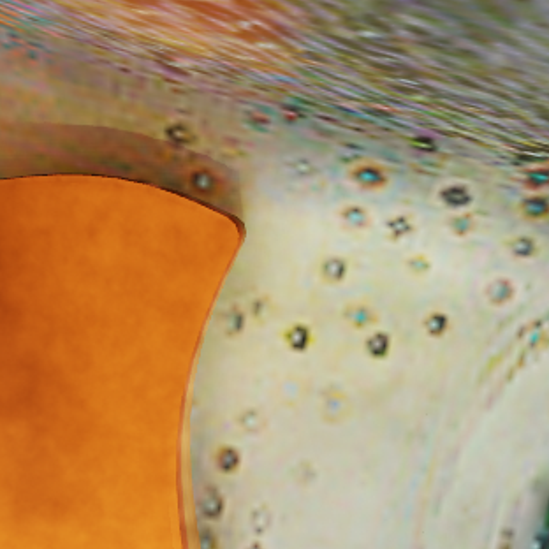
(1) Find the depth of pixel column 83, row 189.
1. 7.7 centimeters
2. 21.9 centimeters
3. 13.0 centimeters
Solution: 3
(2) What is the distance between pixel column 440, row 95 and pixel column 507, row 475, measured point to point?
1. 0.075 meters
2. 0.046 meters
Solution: 1
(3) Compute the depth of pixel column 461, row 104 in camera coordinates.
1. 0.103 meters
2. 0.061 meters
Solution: 1
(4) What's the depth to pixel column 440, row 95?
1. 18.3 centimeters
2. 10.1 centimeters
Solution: 2
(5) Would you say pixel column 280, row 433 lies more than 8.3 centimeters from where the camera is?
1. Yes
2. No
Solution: 1
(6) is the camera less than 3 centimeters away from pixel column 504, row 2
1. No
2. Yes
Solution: 1
